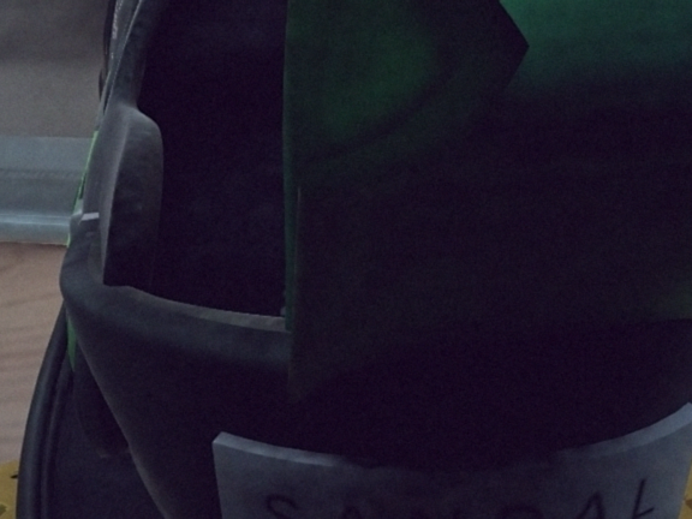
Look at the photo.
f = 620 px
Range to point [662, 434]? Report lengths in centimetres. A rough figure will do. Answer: 3 cm
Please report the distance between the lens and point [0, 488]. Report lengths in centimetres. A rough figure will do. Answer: 8 cm
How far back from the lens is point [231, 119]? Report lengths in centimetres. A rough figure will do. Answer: 12 cm
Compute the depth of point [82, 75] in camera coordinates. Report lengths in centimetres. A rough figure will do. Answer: 22 cm
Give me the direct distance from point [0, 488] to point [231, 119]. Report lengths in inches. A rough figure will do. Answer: 3 in
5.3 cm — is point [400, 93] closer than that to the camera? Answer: Yes
